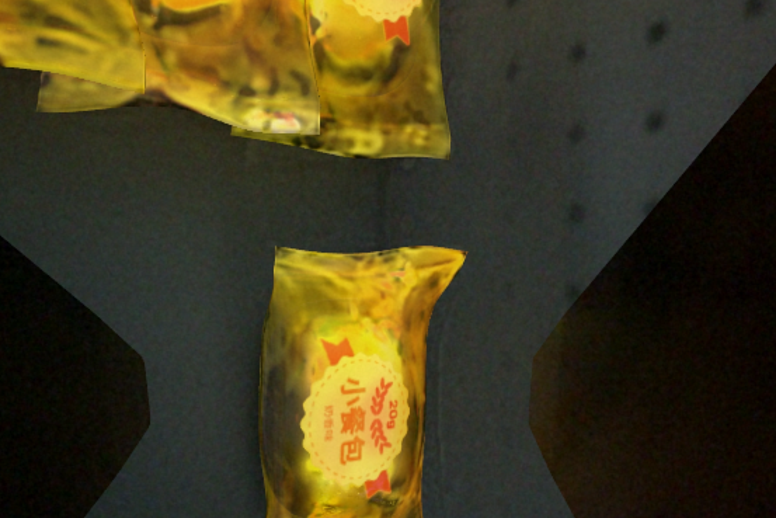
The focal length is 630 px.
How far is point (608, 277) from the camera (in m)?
0.07
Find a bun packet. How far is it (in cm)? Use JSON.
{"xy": [327, 389], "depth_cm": 19.4}
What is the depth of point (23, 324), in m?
0.07
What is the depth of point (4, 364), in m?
0.06
